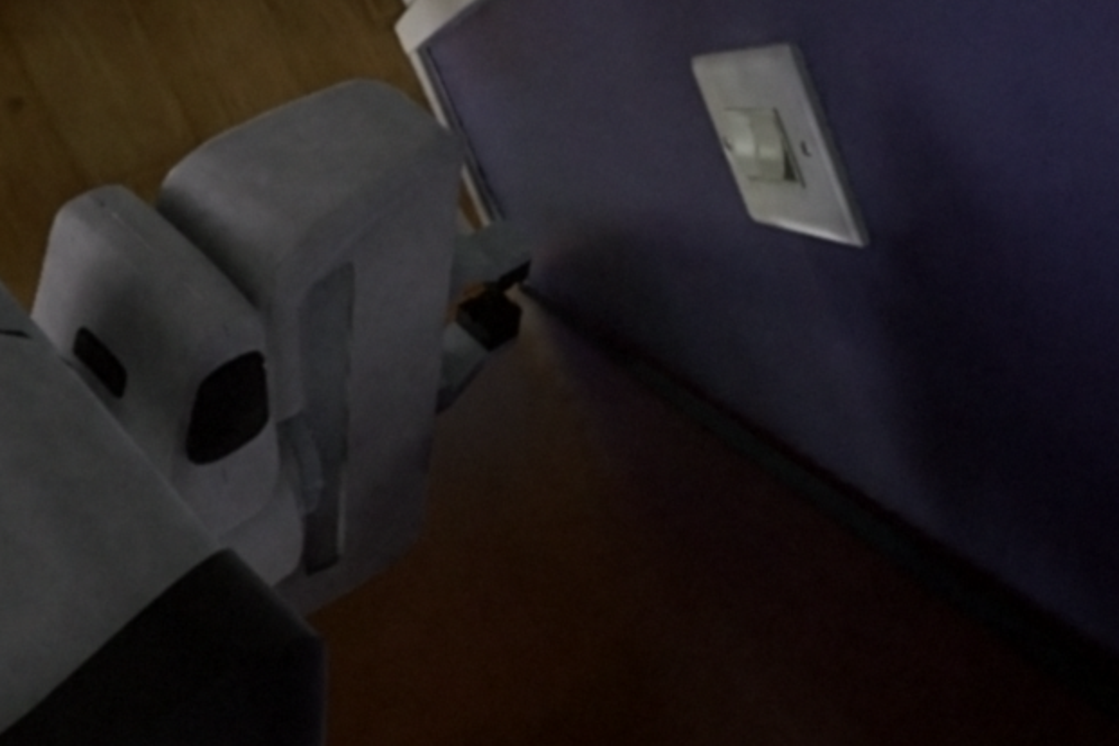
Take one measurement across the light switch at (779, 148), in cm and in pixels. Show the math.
Real size: about 7.8 cm
Edge pixels: (742, 48), (812, 234)
Size in the image = sqrt((812 - 742)^2 + (234 - 48)^2) = 199 px
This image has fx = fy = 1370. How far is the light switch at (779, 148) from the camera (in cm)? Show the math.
Depth = focal length * real size / size in the image = 1370 * 7.8 / 199 = 53.7 cm
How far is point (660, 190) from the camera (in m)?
0.801
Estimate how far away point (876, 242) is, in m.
0.506
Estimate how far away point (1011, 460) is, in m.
0.476
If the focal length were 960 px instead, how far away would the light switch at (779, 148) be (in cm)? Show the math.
Depth = focal length * real size / size in the image = 960 * 7.8 / 199 = 37.6 cm
